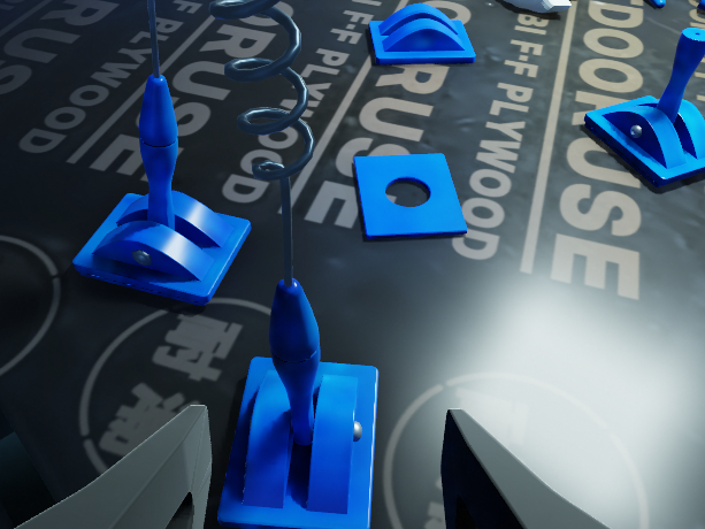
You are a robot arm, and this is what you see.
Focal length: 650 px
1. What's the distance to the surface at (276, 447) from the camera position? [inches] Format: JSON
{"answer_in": 5.8}
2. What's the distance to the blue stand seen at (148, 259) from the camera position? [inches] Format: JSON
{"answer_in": 7.5}
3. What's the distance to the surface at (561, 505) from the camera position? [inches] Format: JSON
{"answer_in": 3.0}
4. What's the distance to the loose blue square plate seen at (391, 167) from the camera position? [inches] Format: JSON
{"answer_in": 9.3}
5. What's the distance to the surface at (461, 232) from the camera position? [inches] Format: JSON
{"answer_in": 8.5}
